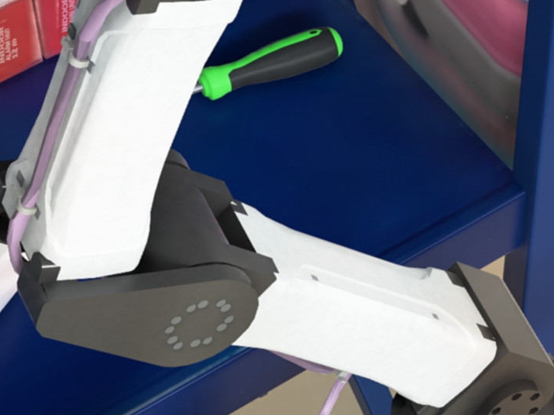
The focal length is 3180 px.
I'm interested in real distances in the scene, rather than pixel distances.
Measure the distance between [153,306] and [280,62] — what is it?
54.2 centimetres

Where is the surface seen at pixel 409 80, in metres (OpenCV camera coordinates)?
(0.085, -0.082, 2.043)

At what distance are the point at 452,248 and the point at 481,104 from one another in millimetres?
132

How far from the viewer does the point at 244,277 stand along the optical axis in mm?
1526

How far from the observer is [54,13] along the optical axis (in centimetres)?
202.5

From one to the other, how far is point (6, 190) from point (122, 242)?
0.063 m

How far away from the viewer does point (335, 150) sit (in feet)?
6.585

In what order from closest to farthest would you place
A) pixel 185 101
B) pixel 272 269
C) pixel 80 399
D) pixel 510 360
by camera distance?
pixel 185 101, pixel 272 269, pixel 510 360, pixel 80 399

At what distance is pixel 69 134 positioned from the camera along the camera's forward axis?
143.4 centimetres

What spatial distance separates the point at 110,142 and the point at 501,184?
60.0 cm

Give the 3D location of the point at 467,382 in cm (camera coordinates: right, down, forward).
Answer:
(10.2, 9.4, 170.5)

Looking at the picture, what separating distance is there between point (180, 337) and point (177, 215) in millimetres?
59

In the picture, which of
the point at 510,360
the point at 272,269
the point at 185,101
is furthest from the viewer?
the point at 510,360

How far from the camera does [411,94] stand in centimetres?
203.6

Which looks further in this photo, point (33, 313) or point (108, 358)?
point (108, 358)

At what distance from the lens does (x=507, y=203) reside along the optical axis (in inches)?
78.08

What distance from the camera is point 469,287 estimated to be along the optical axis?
1.721 meters

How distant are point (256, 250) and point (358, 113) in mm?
471

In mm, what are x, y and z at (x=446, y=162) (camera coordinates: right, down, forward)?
(107, -29, 2001)

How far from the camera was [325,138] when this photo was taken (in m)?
2.013

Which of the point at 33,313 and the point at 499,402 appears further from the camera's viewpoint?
the point at 499,402

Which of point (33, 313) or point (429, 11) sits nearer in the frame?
point (33, 313)

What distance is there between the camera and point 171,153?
156.7 cm
